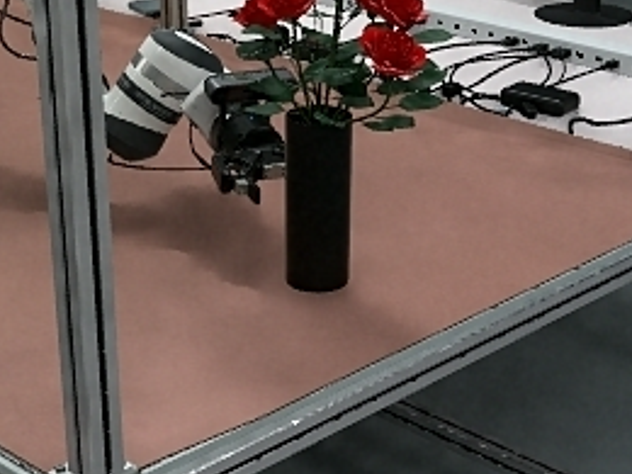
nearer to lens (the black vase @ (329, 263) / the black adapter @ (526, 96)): The black vase
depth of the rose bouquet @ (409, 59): 1.6 meters
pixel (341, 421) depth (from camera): 1.7 meters
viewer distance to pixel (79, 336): 1.3 meters
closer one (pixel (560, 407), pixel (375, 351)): Pixel (375, 351)
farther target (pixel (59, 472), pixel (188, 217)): Pixel (188, 217)
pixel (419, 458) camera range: 2.9 meters
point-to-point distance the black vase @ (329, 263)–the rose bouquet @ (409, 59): 0.3 meters
